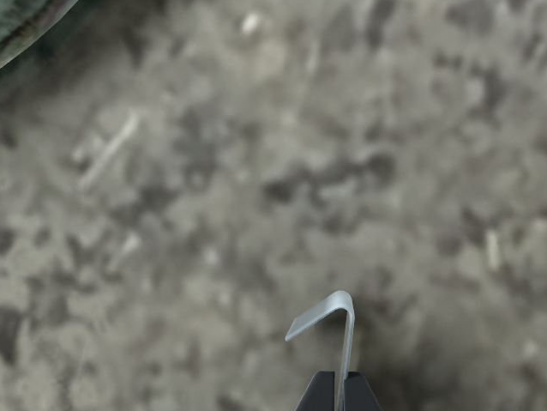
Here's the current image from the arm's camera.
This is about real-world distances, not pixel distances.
distance point [342, 399] and point [342, 295]

From point [342, 399] to point [342, 295] it is 2.1 cm.

Need the closer of point [55, 0] and point [312, 407] to the camera.

Comparing how far point [55, 0] and point [312, 407] are from the camera, the nearer is point [312, 407].

Which has the lower depth value, point [342, 399] or point [29, 1]?

Out of point [342, 399] and point [29, 1], closest to the camera is point [342, 399].

